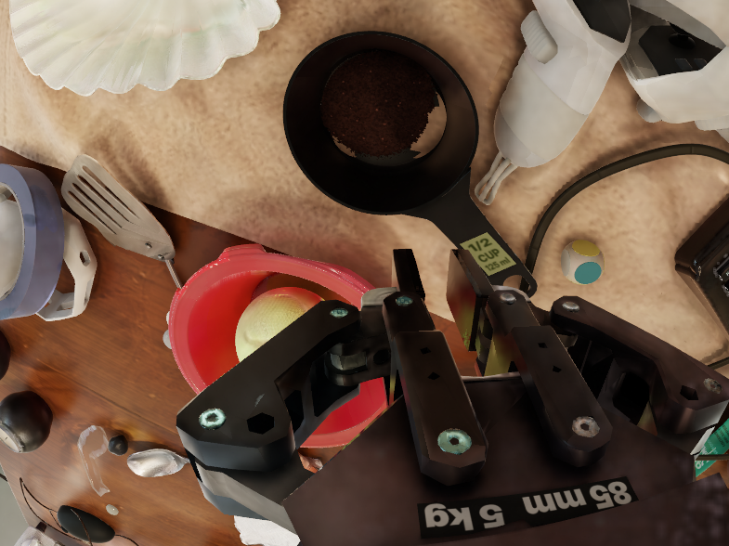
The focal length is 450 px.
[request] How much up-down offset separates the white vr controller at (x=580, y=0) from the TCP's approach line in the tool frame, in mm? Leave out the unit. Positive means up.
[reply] 109
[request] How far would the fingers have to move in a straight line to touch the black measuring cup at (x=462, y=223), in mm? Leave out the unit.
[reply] 53
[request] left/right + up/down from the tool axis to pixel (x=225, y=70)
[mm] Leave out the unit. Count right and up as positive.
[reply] -94, 77
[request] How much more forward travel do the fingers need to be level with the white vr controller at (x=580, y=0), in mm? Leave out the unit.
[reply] 13
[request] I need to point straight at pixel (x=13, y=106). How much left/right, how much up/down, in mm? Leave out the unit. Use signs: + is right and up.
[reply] -264, 76
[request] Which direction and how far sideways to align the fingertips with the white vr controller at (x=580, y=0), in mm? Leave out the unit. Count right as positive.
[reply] 58
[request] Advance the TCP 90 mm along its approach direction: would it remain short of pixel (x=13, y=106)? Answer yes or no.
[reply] Yes.
